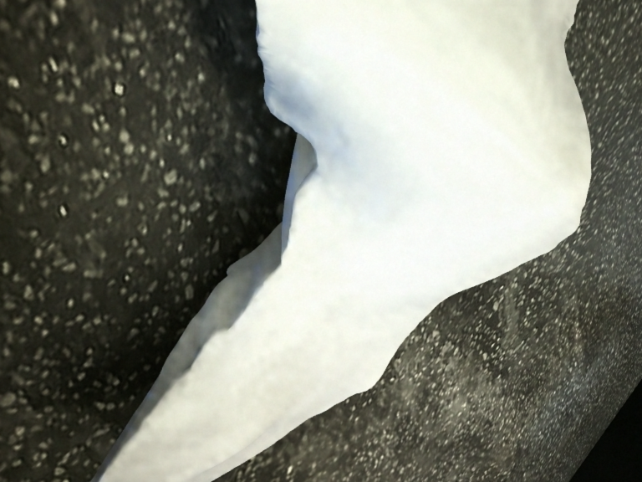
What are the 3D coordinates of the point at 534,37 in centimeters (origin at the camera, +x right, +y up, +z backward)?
(4.0, 3.8, -13.9)

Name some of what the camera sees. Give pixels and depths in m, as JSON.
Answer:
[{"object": "crumpled white paper", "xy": [451, 198], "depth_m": 0.137}]

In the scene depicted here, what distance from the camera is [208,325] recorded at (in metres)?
0.16

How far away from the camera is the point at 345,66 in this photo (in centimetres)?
12.9

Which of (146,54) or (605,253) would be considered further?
(605,253)

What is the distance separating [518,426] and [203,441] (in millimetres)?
250

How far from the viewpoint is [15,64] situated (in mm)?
140

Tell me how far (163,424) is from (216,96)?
0.246 feet

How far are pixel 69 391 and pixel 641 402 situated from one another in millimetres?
935

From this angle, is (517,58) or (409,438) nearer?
(517,58)

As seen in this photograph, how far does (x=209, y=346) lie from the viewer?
6.03 inches

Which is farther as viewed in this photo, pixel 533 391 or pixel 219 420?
pixel 533 391

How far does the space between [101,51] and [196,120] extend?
1.14 inches

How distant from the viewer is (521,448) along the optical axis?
37.7 centimetres

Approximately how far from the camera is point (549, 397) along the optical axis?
1.254 feet

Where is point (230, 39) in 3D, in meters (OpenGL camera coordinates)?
(-0.021, 0.046, -0.173)

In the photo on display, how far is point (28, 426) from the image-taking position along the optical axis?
0.17 meters

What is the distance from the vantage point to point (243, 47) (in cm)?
17.6
